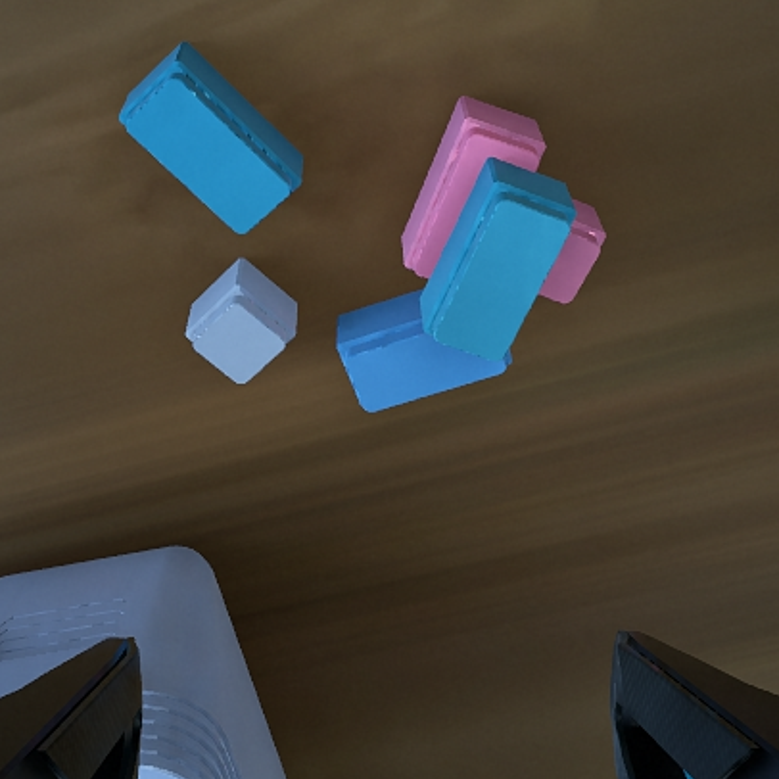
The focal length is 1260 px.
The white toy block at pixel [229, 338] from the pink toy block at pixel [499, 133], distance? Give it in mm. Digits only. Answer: 81
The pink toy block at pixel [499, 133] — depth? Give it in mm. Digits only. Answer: 285
